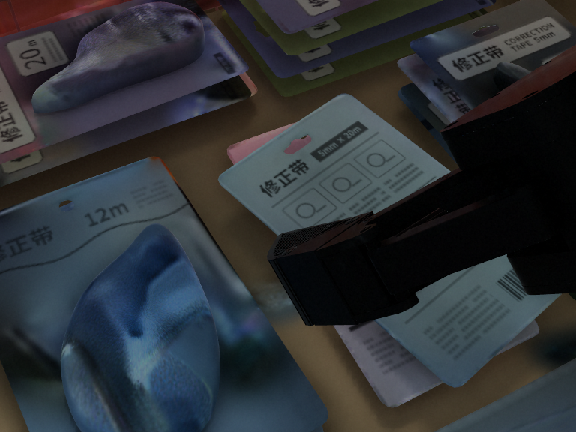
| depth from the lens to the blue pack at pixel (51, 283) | 34.5cm |
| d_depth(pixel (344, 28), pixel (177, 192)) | 6.6cm |
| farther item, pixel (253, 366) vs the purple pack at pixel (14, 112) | The purple pack at pixel (14, 112) |
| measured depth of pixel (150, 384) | 30.3cm |
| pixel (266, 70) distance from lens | 47.1cm |
